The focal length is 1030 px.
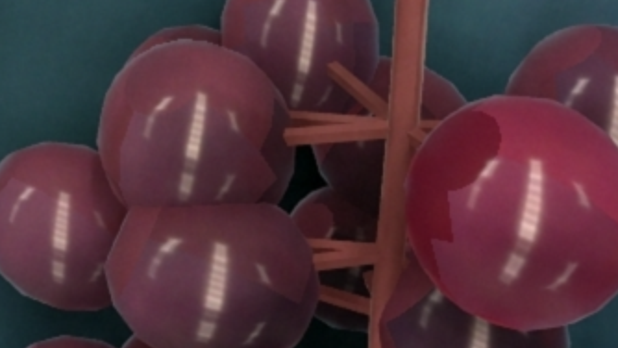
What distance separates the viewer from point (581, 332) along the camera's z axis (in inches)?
5.34

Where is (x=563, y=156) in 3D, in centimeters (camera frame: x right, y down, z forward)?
(1.8, -0.1, 7.5)

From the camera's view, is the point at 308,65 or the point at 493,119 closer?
the point at 493,119

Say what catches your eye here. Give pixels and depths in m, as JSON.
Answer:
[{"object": "grapes", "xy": [478, 223], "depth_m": 0.075}]

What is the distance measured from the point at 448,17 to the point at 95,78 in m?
0.043

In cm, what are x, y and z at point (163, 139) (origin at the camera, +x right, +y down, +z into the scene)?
(-1.2, -0.3, 8.9)

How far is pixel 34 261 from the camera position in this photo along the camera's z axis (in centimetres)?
10.2

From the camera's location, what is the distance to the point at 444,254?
78mm

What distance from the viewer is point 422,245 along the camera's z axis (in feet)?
0.262

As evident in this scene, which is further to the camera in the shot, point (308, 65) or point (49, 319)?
point (49, 319)

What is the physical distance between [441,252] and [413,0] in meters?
0.022

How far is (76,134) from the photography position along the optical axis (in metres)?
0.126

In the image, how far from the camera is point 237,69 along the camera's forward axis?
0.093 metres

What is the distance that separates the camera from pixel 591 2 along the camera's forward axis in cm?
12.3

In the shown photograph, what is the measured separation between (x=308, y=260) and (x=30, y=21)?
49 millimetres

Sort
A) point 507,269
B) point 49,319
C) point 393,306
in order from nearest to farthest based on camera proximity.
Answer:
point 507,269
point 393,306
point 49,319

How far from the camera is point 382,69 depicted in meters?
0.112
